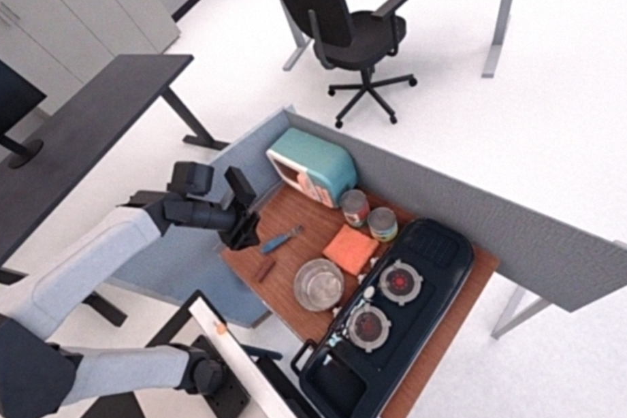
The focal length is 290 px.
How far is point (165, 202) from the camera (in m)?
0.455
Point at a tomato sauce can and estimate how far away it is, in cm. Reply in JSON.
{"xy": [352, 204], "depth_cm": 70.3}
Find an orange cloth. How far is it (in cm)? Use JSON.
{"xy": [353, 244], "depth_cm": 71.6}
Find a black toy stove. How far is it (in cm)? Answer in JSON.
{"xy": [376, 331], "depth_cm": 56.6}
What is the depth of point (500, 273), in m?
0.679
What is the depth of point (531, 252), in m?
0.535
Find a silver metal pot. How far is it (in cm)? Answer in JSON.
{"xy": [316, 288], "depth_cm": 69.4}
